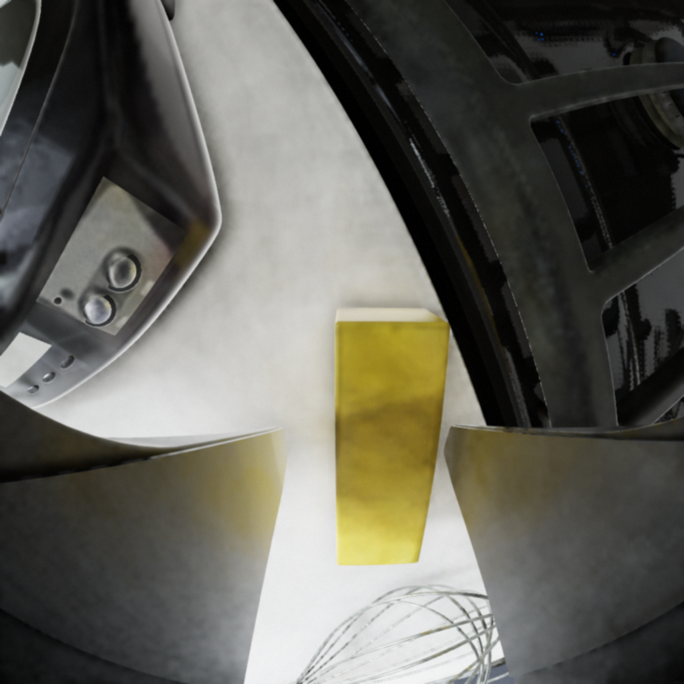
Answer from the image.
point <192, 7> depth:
8 centimetres
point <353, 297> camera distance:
10 centimetres
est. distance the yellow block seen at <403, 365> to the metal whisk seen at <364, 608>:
10 centimetres
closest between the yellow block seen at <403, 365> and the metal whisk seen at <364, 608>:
the yellow block
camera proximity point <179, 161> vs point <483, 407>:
point <179, 161>
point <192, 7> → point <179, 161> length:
9 centimetres
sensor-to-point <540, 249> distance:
7 centimetres
